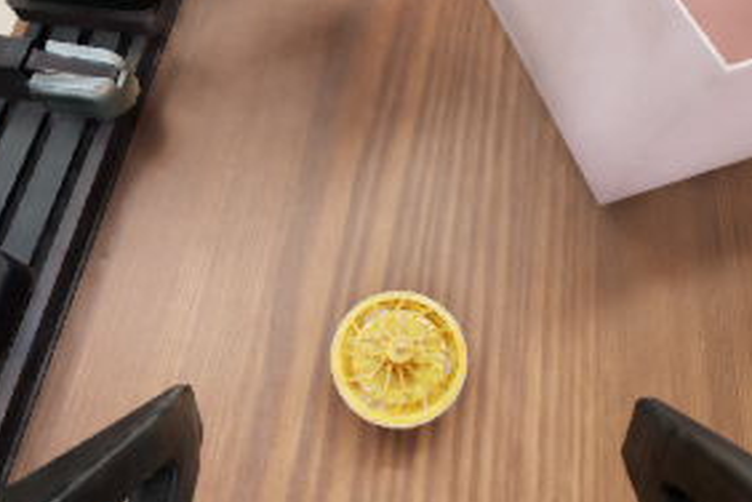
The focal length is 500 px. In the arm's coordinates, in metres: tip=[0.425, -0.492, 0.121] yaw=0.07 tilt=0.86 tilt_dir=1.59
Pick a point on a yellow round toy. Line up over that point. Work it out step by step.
Yellow round toy: pixel (374, 348)
Spot straight below the gripper: (397, 435)
Error right in the picture ≈ -0.011 m
Error up in the picture ≈ 0.031 m
Picture right, in the arm's axes = (cos(yaw), sin(yaw)) = (cos(0.07), sin(0.07)) = (0.998, 0.070)
Picture up, in the arm's axes = (-sin(yaw), cos(yaw)) = (-0.070, 0.998)
Move = error right · picture right + error up · picture up = -0.011 · (0.998, 0.070) + 0.031 · (-0.070, 0.998) = (-0.013, 0.030) m
Goal = tip + move = (0.425, -0.492) + (-0.013, 0.030) = (0.412, -0.462) m
Distance to move = √((-0.013)² + 0.030²) = 0.033 m
Lined up before moving (within 0.02 m)? 0.033 ≥ 0.02, so no
